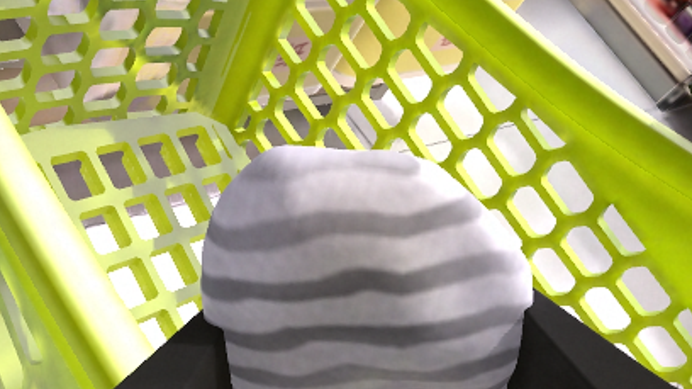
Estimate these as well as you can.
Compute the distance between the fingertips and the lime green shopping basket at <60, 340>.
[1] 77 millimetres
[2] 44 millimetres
[1]

